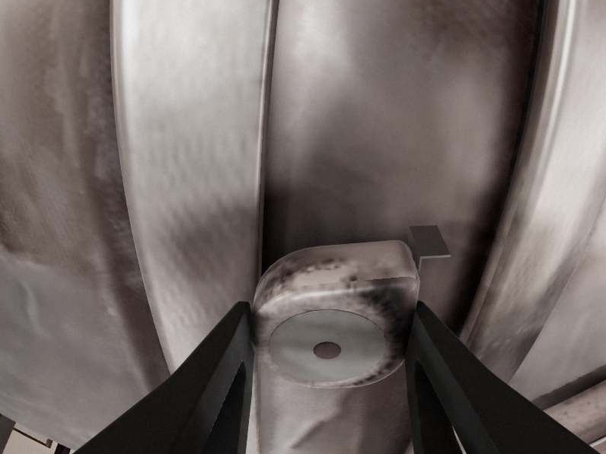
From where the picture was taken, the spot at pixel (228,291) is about 105 millimeters away.
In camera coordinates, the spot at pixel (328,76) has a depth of 77 millimeters.
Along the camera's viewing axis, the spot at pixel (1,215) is 104 millimeters out.
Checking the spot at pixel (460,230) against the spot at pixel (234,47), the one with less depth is the spot at pixel (234,47).
